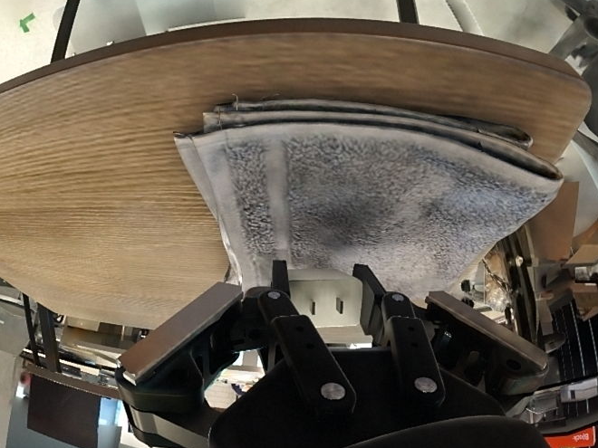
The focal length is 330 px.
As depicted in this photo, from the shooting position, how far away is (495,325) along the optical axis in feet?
0.338

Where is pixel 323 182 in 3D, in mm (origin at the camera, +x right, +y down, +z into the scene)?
(11, -19, 148)

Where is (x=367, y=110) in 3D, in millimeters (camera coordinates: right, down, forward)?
(29, -47, 129)

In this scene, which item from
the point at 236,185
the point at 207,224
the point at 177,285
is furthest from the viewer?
the point at 177,285

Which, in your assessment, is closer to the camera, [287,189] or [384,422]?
[384,422]

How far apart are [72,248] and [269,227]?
21.3cm

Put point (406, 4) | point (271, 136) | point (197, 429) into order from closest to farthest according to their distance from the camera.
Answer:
point (197, 429) → point (271, 136) → point (406, 4)

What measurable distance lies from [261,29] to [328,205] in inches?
3.49

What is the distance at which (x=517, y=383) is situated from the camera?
79 millimetres

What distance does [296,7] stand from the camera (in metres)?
0.687

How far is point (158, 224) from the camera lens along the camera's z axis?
0.219m

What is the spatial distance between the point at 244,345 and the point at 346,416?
59 mm

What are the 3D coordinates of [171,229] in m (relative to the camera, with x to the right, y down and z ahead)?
(-0.092, 0.003, 0.225)

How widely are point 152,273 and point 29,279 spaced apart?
0.807 ft

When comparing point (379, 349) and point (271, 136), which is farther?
point (271, 136)

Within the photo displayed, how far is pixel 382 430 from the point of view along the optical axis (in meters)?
0.066

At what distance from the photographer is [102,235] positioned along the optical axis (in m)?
0.236

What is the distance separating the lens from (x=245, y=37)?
0.110 metres

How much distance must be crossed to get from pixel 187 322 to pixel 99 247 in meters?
0.217

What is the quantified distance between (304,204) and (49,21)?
103.3cm

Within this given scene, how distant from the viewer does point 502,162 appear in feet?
0.376

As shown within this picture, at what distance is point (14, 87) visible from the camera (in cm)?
11.4

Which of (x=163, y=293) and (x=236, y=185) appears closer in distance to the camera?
(x=236, y=185)
